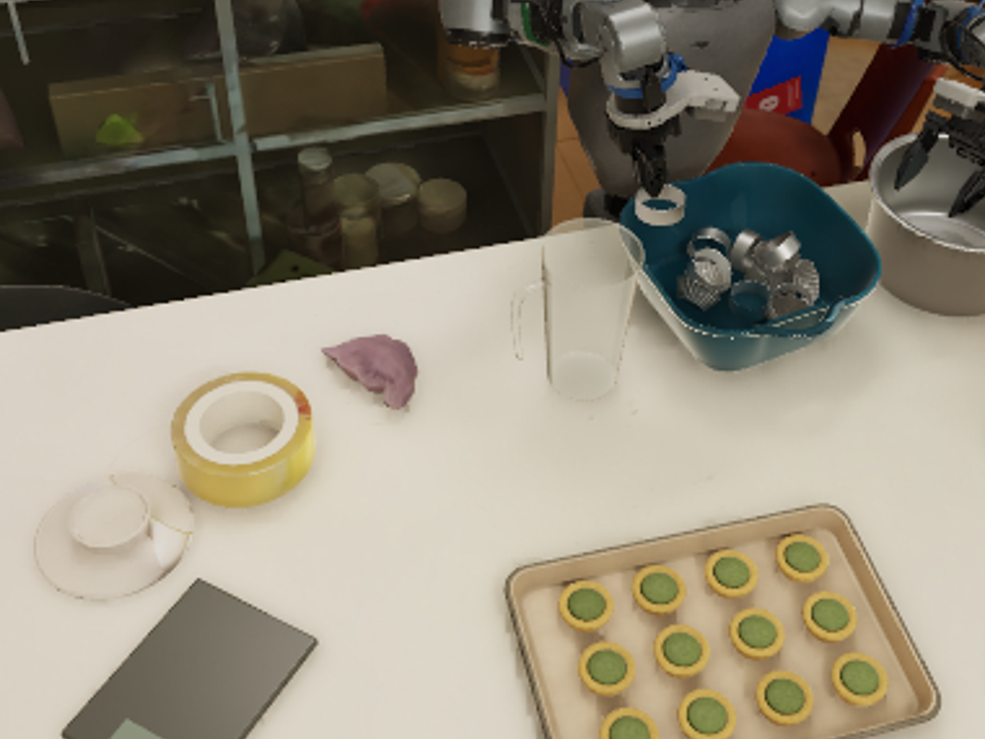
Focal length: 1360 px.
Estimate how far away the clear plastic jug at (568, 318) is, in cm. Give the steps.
True size ≈ 18.6 cm
Opposite edges: (552, 388), (592, 218)
Apparent size = √((592 - 552)² + (388 - 218)²) = 175 px
Distance from the camera = focal length × true size / apparent size = 1360 × 18.6 / 175 = 144.5 cm
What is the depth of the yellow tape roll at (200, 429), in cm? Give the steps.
True size ≈ 12.7 cm
Opposite edges: (174, 453), (313, 425)
Apparent size = √((313 - 174)² + (453 - 425)²) = 142 px
Distance from the camera = focal length × true size / apparent size = 1360 × 12.7 / 142 = 121.6 cm
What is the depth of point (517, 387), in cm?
140.8
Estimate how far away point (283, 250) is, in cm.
225.9
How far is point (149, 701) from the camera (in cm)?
111.0
